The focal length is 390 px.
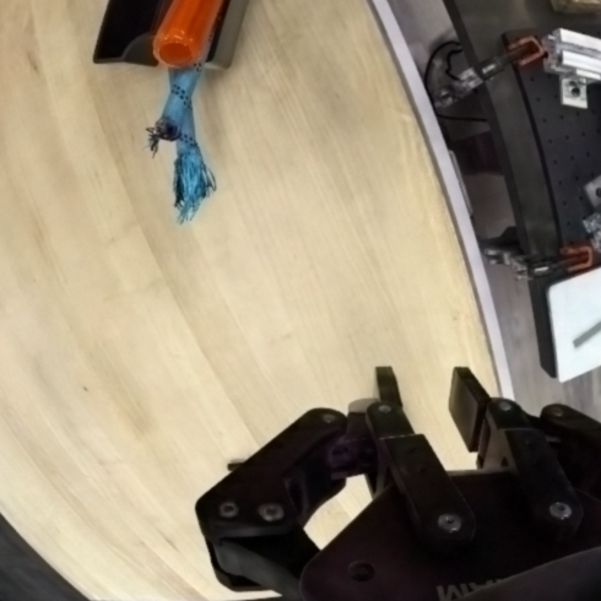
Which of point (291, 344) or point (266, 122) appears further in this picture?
point (291, 344)

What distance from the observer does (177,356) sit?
0.342m

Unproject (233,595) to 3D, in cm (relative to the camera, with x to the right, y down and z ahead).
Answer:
(-12.0, 44.1, 46.8)

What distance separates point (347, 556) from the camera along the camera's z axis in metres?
0.064

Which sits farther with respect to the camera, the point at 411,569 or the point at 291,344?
the point at 291,344

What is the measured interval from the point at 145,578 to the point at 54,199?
556mm

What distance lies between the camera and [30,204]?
1.024 ft

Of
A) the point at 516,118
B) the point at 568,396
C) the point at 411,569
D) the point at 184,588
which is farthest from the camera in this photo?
the point at 568,396

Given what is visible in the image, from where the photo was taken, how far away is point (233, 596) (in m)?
0.469

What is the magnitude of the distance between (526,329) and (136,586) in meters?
1.315

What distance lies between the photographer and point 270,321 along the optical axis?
0.322 meters

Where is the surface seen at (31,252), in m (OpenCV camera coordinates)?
(-0.272, -0.051, 0.327)

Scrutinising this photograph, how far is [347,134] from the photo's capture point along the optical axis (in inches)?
10.67

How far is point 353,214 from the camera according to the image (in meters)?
0.289

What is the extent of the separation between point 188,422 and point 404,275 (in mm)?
248

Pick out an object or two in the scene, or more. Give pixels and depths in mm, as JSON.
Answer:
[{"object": "orange screwdriver", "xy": [180, 19], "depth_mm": 167}, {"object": "blue rope", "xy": [189, 146], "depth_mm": 223}]

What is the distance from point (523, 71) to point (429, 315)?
0.306 metres

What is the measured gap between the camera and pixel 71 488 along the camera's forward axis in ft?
1.400
